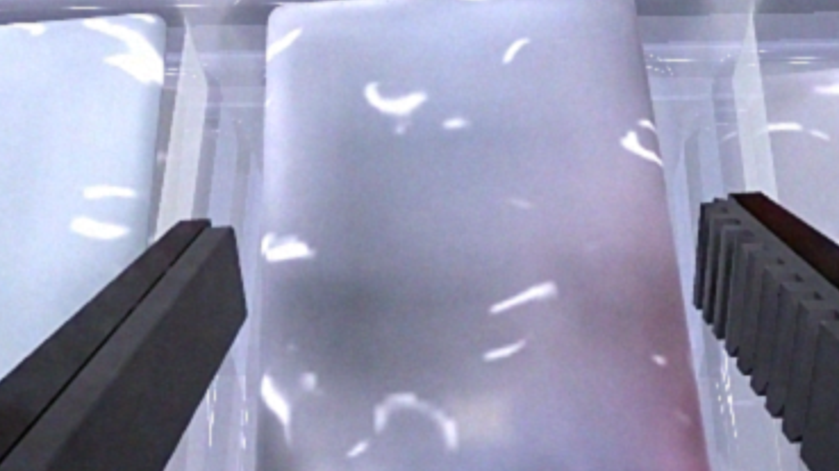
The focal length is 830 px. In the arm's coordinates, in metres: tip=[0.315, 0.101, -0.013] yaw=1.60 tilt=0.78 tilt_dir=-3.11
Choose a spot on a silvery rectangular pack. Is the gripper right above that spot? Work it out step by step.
Silvery rectangular pack: pixel (483, 192)
Where the gripper would land: (469, 307)
Gap right in the image ≈ 0.003 m
Gap up in the image ≈ 0.017 m
Image right, in the arm's axes = (cos(yaw), sin(yaw)) = (cos(1.60), sin(1.60)) = (-0.029, 1.000)
Image up, in the arm's axes = (-sin(yaw), cos(yaw)) = (-1.000, -0.029)
Move = gap right × image right + gap up × image up = 0.003 × (-0.029, 1.000) + 0.017 × (-1.000, -0.029) = (-0.017, 0.003) m
Goal = tip + move = (0.315, 0.101) + (-0.017, 0.003) = (0.298, 0.104) m
Length of the move = √((-0.017)² + 0.003²) = 0.017 m
Lined up (within 0.02 m)? 0.017 < 0.02, so yes
